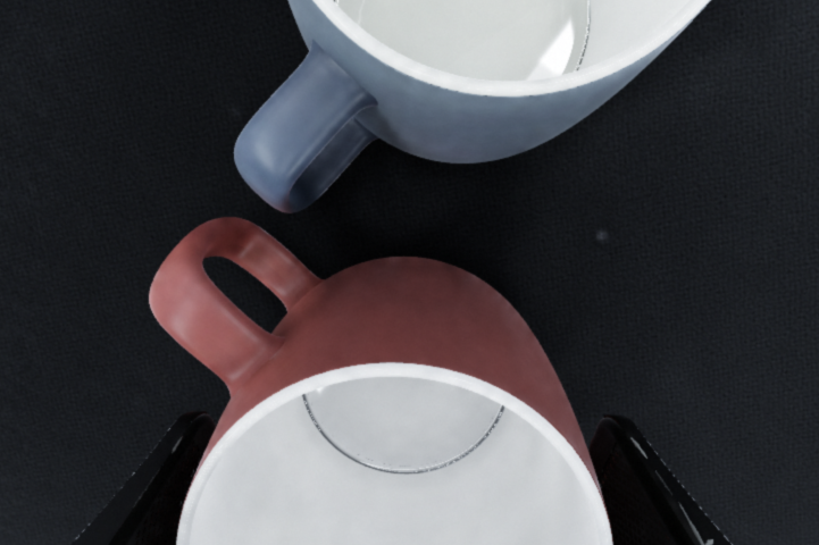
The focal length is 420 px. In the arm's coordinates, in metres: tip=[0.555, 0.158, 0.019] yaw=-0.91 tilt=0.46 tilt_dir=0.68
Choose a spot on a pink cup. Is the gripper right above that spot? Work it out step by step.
Pink cup: pixel (384, 424)
Going straight down, the gripper lands at: (407, 361)
Error right in the picture: about -0.008 m
Error up in the picture: about -0.024 m
Picture right, in the arm's axes = (cos(yaw), sin(yaw)) = (cos(-0.91), sin(-0.91)) = (0.614, -0.790)
Picture up, in the arm's axes = (-sin(yaw), cos(yaw)) = (0.790, 0.614)
Move = error right * picture right + error up * picture up = -0.008 * (0.614, -0.790) + (-0.024) * (0.790, 0.614) = (-0.024, -0.008) m
Target = tip + move = (0.555, 0.158) + (-0.024, -0.008) = (0.531, 0.150) m
Length of the move = sqrt((-0.024)^2 + (-0.008)^2) = 0.025 m
Lined up (within 0.02 m)? 0.025 >= 0.02, so no
